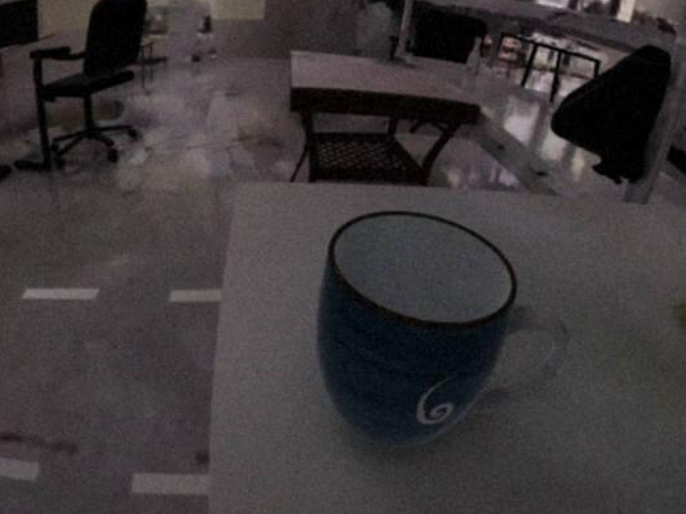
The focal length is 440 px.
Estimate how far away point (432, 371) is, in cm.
15.3
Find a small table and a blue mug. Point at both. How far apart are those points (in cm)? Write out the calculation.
Small table: pixel (436, 95), depth ≈ 135.1 cm
Blue mug: pixel (399, 281), depth ≈ 22.4 cm
Difference across the image ≈ 58.3 cm
Depth difference = 135.1 - 22.4 = 112.7 cm
Distance = √(difference across the image² + depth difference²) = √(58.3² + 112.7²) = 126.9 cm
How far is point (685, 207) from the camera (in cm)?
106.6
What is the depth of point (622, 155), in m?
0.717
